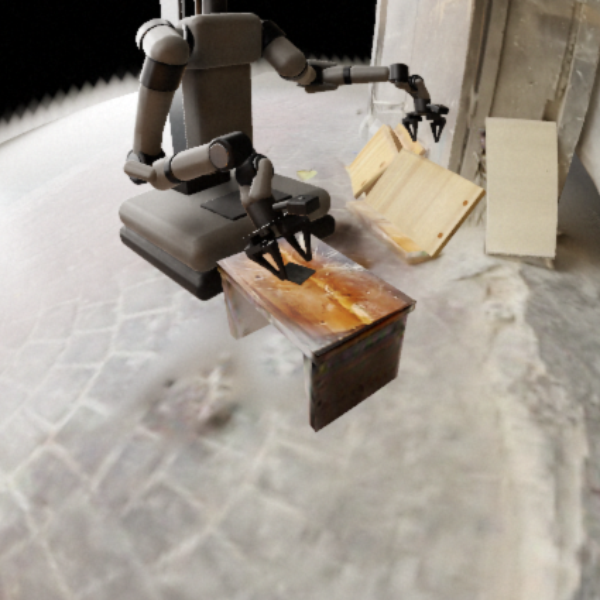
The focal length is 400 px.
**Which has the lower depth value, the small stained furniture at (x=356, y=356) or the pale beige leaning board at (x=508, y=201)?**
The small stained furniture.

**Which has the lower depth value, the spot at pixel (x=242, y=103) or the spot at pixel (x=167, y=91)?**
The spot at pixel (x=167, y=91).

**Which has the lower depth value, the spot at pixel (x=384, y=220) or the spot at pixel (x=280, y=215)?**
The spot at pixel (x=280, y=215).

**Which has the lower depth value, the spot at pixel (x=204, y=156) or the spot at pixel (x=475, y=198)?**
The spot at pixel (x=204, y=156).

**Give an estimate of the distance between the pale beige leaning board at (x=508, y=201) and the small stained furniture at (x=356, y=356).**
About 744 mm.

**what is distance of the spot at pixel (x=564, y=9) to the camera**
About 765 mm.

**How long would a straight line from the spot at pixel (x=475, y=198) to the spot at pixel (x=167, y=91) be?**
About 855 mm.

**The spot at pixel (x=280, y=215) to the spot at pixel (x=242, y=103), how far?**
About 446 mm.

